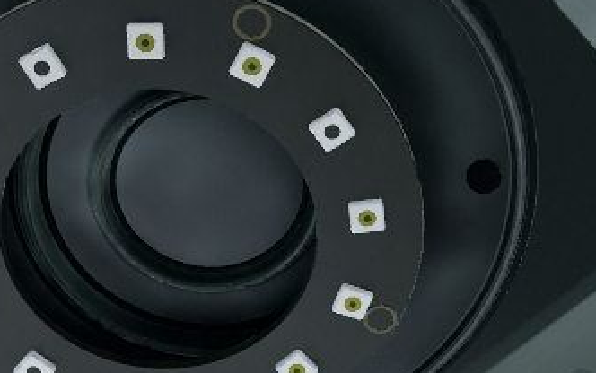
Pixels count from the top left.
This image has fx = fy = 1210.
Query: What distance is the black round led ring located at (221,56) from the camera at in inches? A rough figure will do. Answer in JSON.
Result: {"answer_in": 5}
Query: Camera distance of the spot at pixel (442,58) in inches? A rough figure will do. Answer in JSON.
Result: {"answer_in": 5}
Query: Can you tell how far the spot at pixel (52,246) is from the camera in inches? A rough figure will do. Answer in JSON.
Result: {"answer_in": 5}
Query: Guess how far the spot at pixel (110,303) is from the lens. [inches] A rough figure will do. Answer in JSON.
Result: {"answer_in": 6}
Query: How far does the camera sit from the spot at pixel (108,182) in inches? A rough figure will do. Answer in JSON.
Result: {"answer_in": 5}
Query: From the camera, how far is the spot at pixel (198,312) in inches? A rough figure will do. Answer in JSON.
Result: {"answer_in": 6}
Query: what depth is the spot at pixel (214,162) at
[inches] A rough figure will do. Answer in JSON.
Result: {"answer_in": 5}
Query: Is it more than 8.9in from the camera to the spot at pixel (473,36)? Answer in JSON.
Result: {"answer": false}
